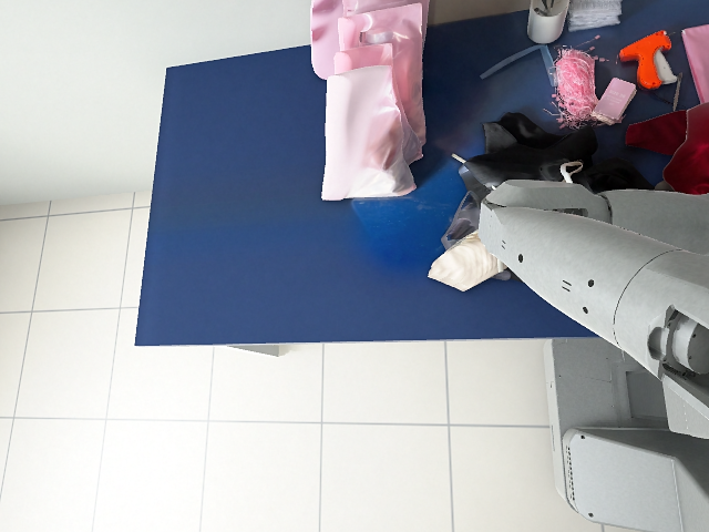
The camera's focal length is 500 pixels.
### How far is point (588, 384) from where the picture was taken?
approximately 1.40 meters

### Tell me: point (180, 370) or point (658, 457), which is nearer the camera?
point (658, 457)

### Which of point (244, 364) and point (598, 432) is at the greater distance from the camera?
point (244, 364)

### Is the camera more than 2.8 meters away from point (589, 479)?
no

